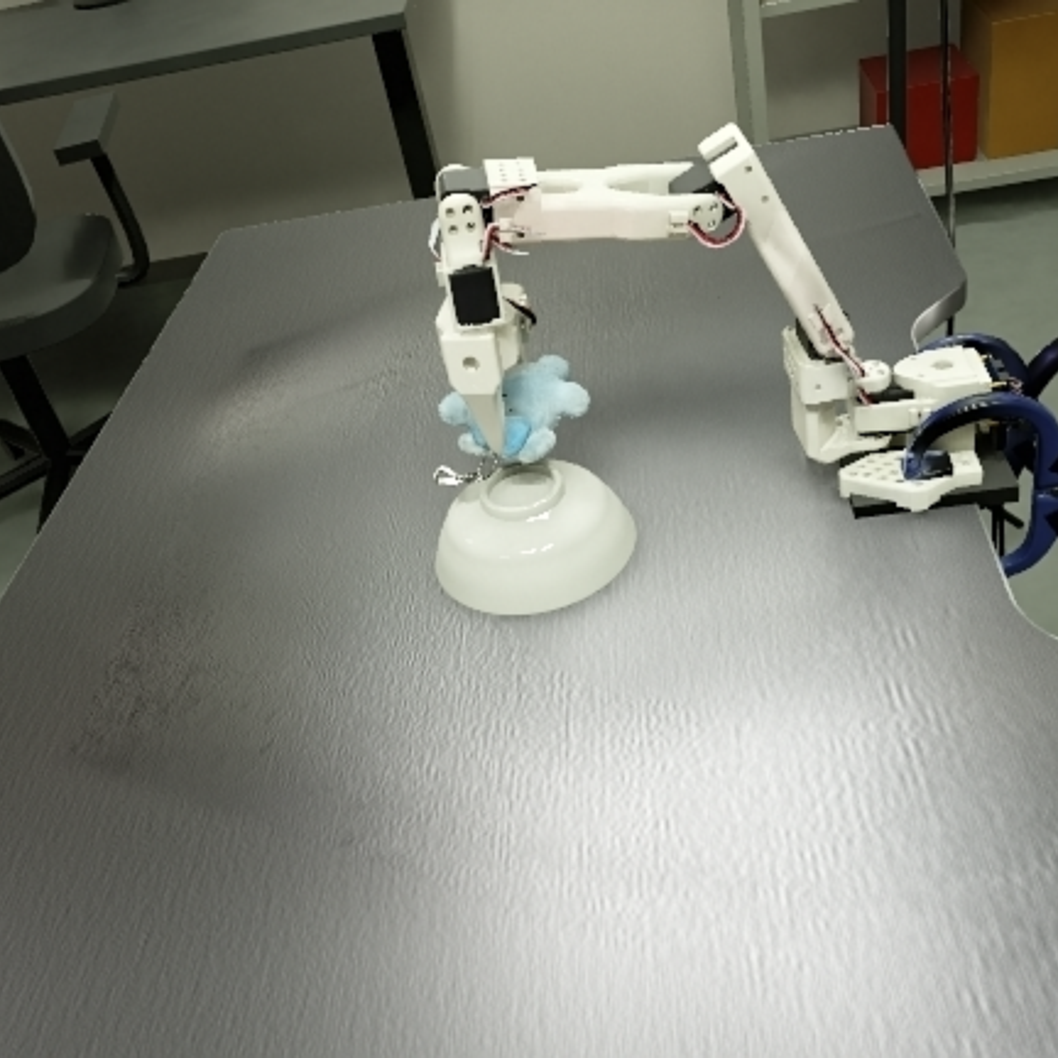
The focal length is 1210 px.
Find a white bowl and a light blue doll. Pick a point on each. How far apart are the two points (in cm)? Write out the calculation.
White bowl: at (559, 520), depth: about 76.7 cm
Light blue doll: at (530, 407), depth: about 76.6 cm
Gap in the image plane: about 7.4 cm
Depth gap = 76.7 - 76.6 = 0.1 cm
Straight-line distance = sqrt(gap in the image plane^2 + depth gap^2) = sqrt(7.4^2 + 0.1^2) = 7.4 cm
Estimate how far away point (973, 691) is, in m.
0.651
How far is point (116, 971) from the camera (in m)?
0.613
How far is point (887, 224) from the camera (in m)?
1.096
